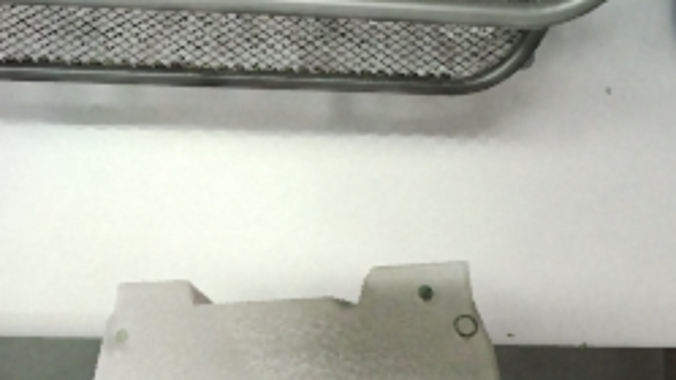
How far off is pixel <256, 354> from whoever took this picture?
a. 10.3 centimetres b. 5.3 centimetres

a

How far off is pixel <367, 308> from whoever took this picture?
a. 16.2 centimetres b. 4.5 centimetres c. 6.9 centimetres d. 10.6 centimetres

d

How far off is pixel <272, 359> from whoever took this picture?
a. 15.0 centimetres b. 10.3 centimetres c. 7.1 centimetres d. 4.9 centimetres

b

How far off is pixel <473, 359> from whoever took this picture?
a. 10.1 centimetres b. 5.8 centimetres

a

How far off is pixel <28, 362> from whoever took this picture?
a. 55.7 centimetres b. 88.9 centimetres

b

